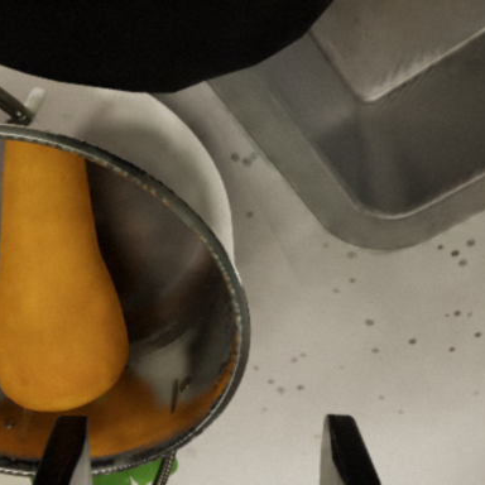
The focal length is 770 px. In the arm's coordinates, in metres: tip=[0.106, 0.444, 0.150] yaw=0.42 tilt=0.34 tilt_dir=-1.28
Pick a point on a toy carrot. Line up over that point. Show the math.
Toy carrot: pixel (57, 358)
Going straight down, the gripper lands at: (218, 210)
Gap right in the image ≈ -0.048 m
Gap up in the image ≈ -0.026 m
Image right, in the arm's axes = (cos(yaw), sin(yaw)) = (cos(0.42), sin(0.42)) = (0.913, 0.408)
Image up, in the arm's axes = (-sin(yaw), cos(yaw)) = (-0.408, 0.913)
Move = gap right × image right + gap up × image up = -0.048 × (0.913, 0.408) + (-0.026) × (-0.408, 0.913) = (-0.033, -0.043) m
Target = tip + move = (0.106, 0.444) + (-0.033, -0.043) = (0.073, 0.401) m
Length of the move = √((-0.033)² + (-0.043)²) = 0.054 m
Lined up already (within 0.02 m)? 0.054 ≥ 0.02, so no
